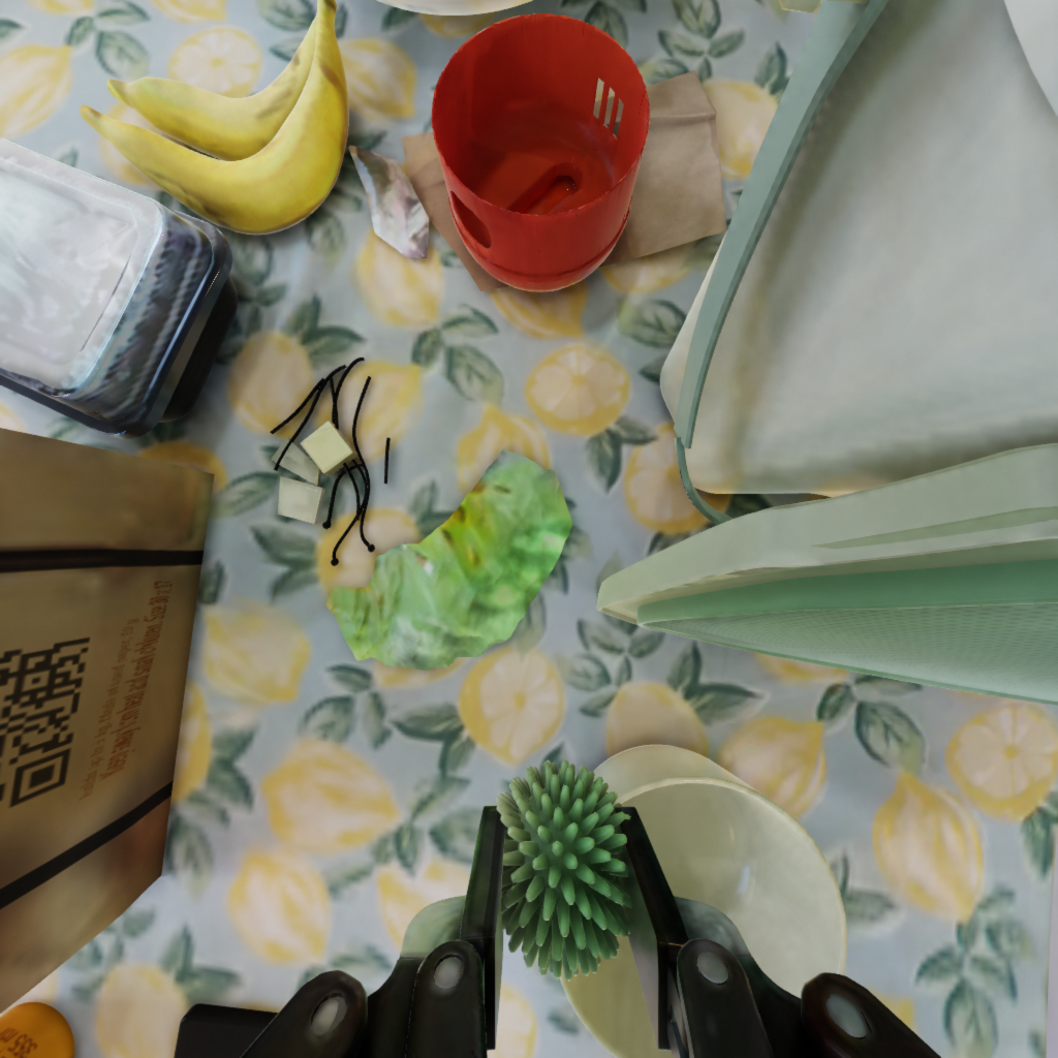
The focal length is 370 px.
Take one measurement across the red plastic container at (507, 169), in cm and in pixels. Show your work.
Physical size ≈ 12.1 cm
Opposite edges: (443, 174), (648, 127)
Size in pixels = √((648 − 443)² + (174 − 127)²) = 210 px
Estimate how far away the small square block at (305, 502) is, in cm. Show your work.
Physical size ≈ 3.1 cm
Opposite edges: (279, 495), (321, 506)
Size in pixels = √((321 − 279)² + (506 − 495)²) = 43 px
Depth = focal length × physical size / size in pixels = 370 × 3.1 / 43 = 26.7 cm
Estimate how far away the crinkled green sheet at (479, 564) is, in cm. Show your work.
Physical size ≈ 18.1 cm
Opposite edges: (363, 660), (563, 496)
Size in pixels = √((563 − 363)² + (660 − 496)²) = 259 px
Depth = focal length × physical size / size in pixels = 370 × 18.1 / 259 = 25.9 cm
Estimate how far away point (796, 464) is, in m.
0.142
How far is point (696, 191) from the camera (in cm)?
25.7
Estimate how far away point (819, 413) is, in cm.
12.0
